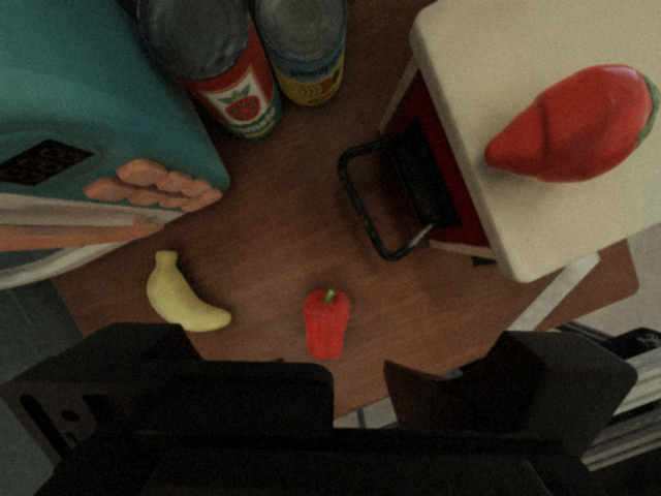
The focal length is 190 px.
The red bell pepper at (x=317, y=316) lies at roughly 16.7 cm from the camera.
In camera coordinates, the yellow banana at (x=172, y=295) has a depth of 18.2 cm.
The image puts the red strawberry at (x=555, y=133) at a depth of 6.9 cm.
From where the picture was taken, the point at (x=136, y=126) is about 8.6 cm away.
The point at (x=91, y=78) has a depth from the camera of 7.3 cm.
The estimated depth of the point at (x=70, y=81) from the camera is 6.8 cm.
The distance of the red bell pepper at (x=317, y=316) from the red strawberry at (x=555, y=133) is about 16.8 cm.
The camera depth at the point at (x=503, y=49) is 9.3 cm.
